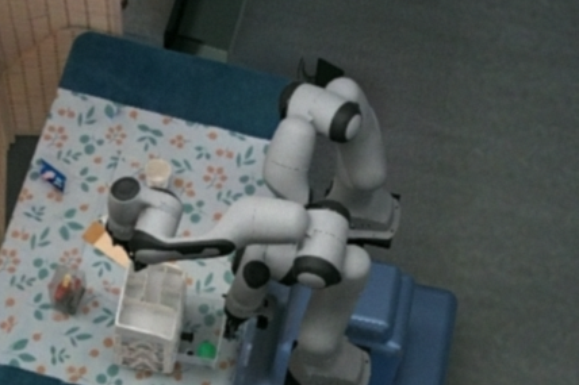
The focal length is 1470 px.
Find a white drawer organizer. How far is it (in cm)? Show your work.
Pixel: (144, 328)
Endpoints: (159, 371), (180, 266)
Apparent size = √((180 - 159)² + (371 - 266)²) = 107 px
Physical size ≈ 30.3 cm
Distance = focal length × physical size / apparent size = 1470 × 30.3 / 107 = 416.3 cm
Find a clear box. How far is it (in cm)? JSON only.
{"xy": [71, 284], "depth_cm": 394.7}
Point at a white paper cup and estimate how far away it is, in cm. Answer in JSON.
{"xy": [158, 174], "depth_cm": 423.7}
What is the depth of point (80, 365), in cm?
397.3
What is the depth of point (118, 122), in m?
4.314
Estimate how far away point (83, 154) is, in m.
4.259
